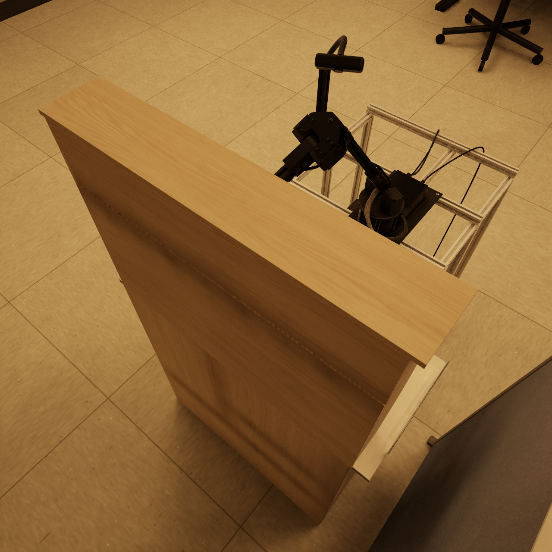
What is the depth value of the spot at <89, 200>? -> I'd estimate 0.79 m.
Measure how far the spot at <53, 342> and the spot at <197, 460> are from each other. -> 0.71 m or so.
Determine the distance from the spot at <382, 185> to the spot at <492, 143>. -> Close to 1.74 m.
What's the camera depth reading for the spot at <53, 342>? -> That's 1.69 m.
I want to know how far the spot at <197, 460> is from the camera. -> Depth: 1.45 m.
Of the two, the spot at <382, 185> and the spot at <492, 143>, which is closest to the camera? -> The spot at <382, 185> is nearer the lens.
